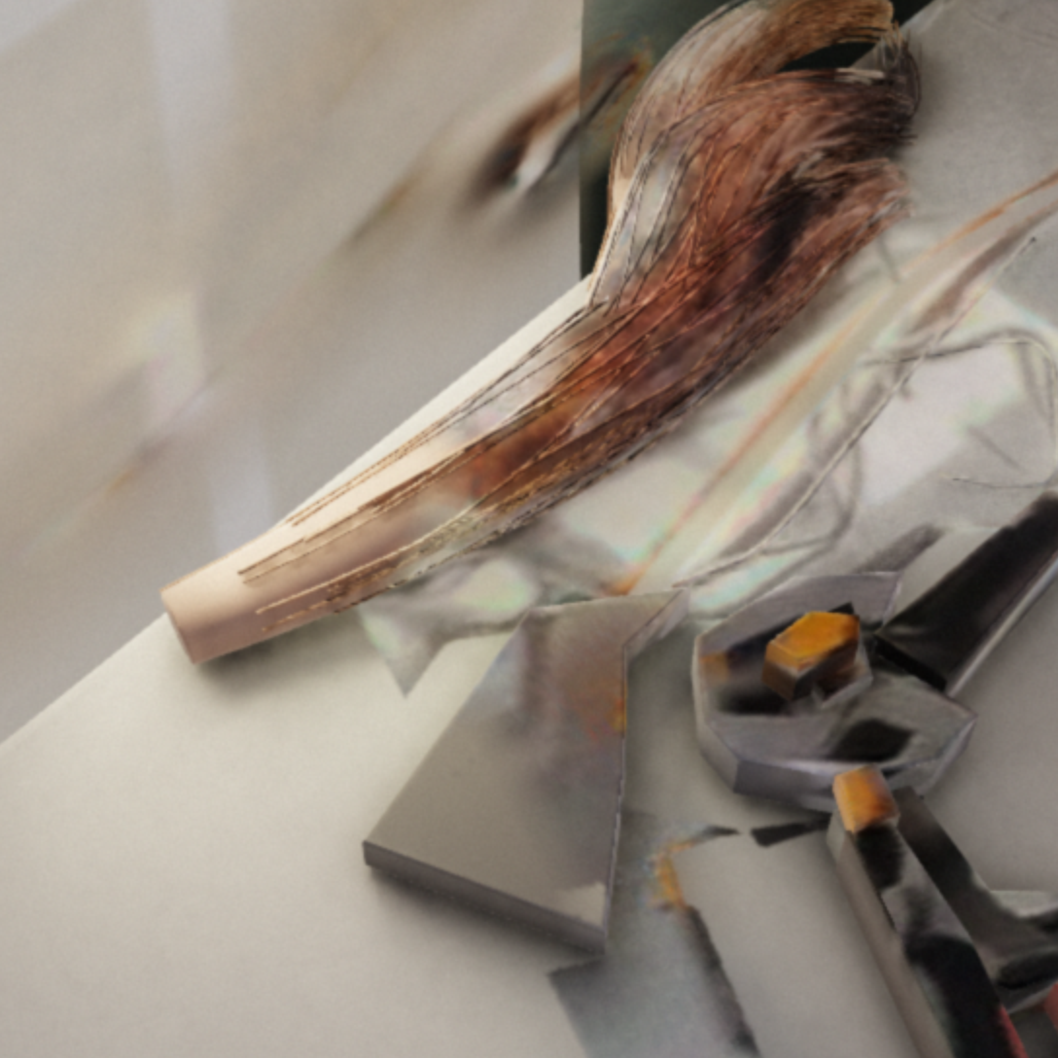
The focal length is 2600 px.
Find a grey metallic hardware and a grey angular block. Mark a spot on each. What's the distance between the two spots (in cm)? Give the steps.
Grey metallic hardware: at (763, 710), depth ≈ 89.1 cm
Grey angular block: at (555, 712), depth ≈ 89.6 cm
Offset in the image plane ≈ 7.2 cm
Depth offset = 89.6 - 89.1 = 0.5 cm
Straight-line distance = sqrt(offset in the image plane^2 + depth offset^2) = sqrt(7.2^2 + 0.5^2) = 7.2 cm
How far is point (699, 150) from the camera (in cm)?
97.1
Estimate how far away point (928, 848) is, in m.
0.873
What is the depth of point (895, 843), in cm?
86.0
